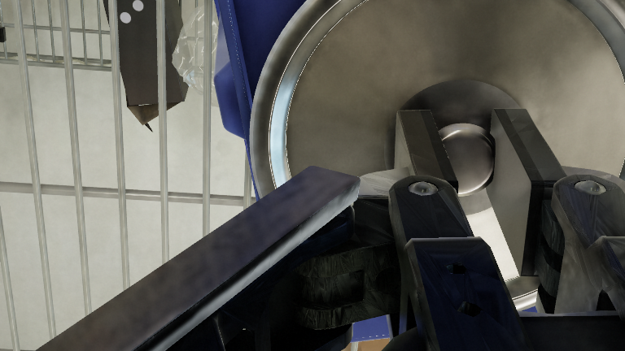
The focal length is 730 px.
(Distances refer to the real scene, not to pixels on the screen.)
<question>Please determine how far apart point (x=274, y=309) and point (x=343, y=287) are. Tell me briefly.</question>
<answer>approx 13mm</answer>
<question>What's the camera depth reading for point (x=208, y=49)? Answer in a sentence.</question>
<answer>I'd say 315mm.</answer>
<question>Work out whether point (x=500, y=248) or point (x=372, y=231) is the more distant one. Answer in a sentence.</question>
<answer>My answer is point (x=500, y=248).</answer>
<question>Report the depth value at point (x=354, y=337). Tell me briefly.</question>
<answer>Roughly 224mm from the viewpoint.</answer>
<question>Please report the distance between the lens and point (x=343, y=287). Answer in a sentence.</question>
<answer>That's 125mm.</answer>
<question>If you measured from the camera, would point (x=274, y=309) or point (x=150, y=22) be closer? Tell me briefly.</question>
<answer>Should be point (x=274, y=309).</answer>
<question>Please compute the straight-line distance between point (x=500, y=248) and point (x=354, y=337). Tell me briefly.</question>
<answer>approx 61mm</answer>
